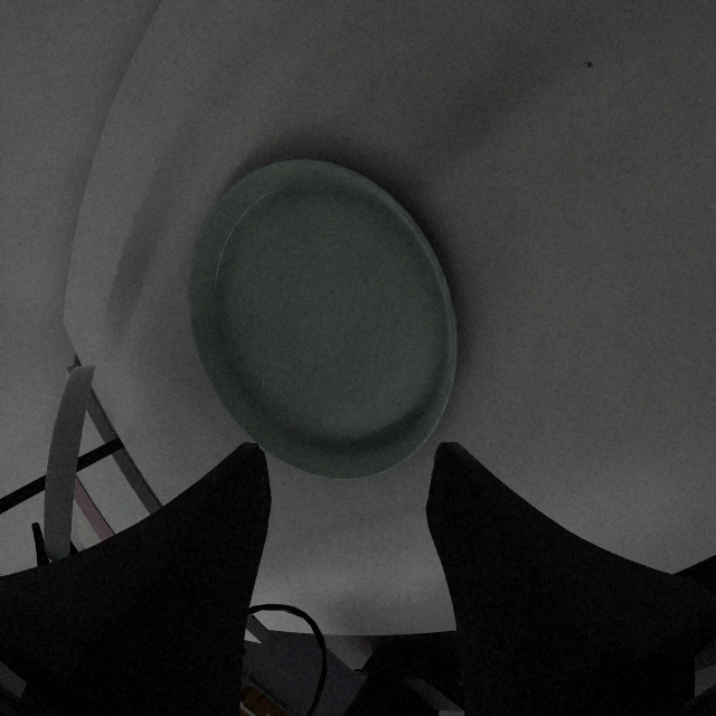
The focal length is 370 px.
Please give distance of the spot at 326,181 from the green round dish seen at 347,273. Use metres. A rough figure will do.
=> About 0.05 m
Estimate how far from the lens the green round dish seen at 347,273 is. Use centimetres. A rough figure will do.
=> About 19 cm
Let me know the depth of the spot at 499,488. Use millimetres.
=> About 62 mm
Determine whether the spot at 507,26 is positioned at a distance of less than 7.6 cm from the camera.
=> No
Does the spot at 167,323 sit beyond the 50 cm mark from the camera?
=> No
